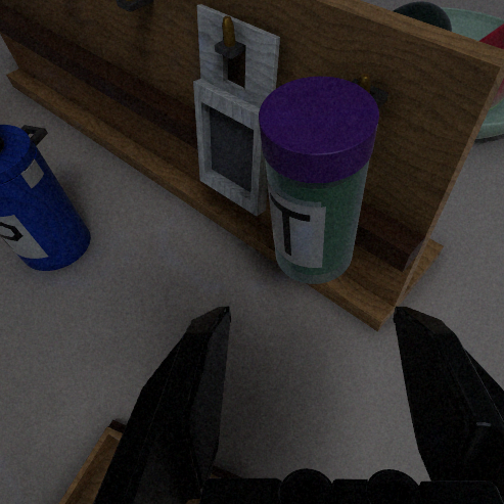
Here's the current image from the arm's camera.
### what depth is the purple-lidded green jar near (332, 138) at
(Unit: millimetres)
122 millimetres

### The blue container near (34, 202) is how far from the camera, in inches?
9.0 inches

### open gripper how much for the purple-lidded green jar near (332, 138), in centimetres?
3.6 centimetres

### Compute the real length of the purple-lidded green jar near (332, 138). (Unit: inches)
3.2 inches

